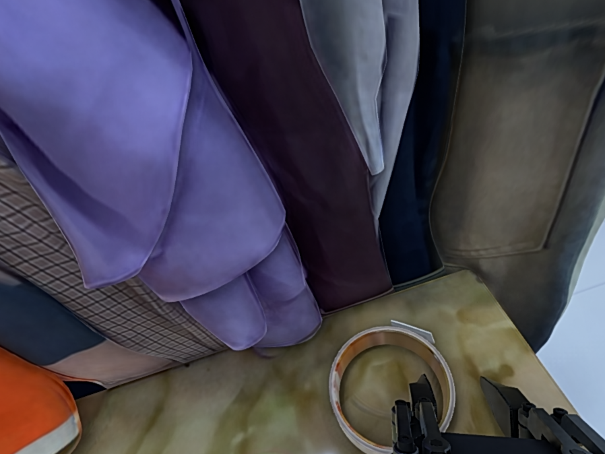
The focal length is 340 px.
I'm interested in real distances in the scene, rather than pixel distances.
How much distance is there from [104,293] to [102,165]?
10.5 cm

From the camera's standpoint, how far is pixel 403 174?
250 millimetres

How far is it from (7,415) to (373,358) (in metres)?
0.25

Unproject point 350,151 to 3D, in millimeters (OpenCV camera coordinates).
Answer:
(28, -43, 195)

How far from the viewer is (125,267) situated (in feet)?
0.54

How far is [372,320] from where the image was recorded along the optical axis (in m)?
0.29

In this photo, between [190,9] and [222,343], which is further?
[222,343]

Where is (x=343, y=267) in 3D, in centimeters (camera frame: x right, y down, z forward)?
(3.2, 3.1, 25.6)

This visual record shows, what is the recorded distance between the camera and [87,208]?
15.3cm

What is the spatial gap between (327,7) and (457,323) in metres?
0.25

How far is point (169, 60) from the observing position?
0.439ft

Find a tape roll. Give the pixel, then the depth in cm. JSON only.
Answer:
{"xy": [418, 344], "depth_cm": 25.5}

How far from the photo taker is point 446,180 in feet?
0.88

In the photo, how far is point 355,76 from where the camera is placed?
15.1cm

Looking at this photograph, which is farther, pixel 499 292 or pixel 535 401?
pixel 499 292

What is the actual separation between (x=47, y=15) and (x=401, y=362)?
0.28m

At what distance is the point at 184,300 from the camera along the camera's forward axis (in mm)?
205

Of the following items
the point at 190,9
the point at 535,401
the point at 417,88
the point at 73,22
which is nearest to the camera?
the point at 73,22
